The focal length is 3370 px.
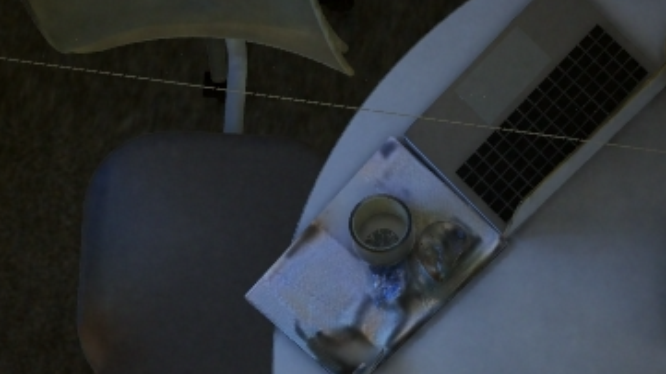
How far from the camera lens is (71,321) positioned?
17.402 ft

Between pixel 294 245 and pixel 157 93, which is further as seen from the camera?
pixel 157 93

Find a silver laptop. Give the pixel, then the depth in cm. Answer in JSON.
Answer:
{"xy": [593, 61], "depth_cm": 459.2}

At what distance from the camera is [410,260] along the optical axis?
4.51m

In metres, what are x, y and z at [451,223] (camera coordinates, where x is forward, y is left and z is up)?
(4.524, -0.158, -0.050)

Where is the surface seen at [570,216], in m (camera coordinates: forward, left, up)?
(4.523, -0.319, -0.040)

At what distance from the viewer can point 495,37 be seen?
4633 mm

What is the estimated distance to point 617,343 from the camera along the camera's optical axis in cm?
444.8

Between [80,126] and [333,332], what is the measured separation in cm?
107.5

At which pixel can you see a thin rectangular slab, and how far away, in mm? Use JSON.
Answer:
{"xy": [360, 295], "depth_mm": 4499}

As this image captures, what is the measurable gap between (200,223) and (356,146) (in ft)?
1.19

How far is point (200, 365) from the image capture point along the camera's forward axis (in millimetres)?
4769

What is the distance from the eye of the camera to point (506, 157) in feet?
14.92

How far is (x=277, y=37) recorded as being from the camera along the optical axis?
15.768ft

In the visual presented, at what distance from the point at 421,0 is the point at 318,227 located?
100.2cm

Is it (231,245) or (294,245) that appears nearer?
(294,245)

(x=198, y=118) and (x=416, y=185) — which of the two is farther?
(x=198, y=118)

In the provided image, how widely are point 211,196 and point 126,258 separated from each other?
153 millimetres

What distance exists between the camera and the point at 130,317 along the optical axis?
4807mm
